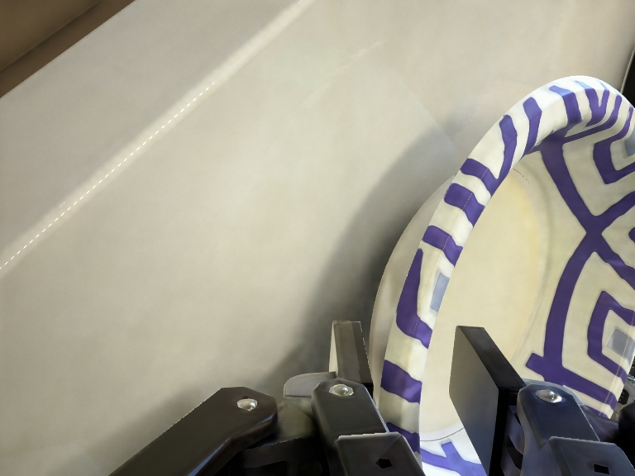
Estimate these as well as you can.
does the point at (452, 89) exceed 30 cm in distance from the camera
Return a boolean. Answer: false
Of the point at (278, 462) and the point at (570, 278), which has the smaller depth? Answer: the point at (278, 462)
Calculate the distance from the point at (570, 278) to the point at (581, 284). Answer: 0.5 cm
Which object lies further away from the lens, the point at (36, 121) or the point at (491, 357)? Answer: the point at (491, 357)
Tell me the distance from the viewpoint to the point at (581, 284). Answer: 23.9 cm
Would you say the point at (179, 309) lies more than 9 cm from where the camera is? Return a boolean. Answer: true
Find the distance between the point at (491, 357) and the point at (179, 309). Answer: 7.5 cm
